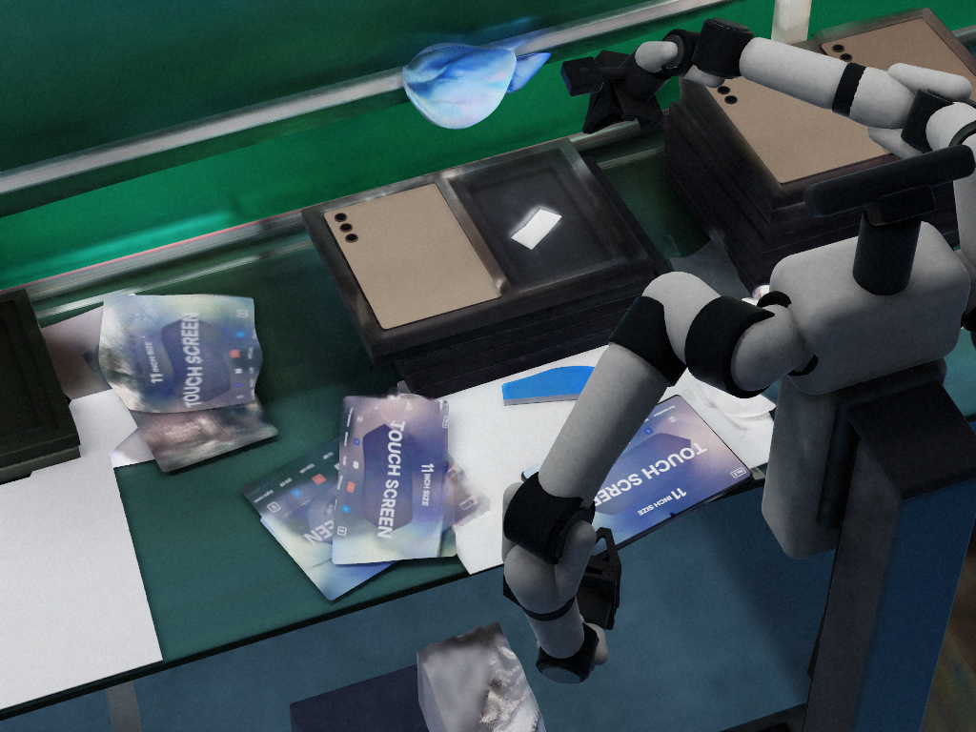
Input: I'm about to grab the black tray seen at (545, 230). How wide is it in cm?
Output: Around 41 cm.
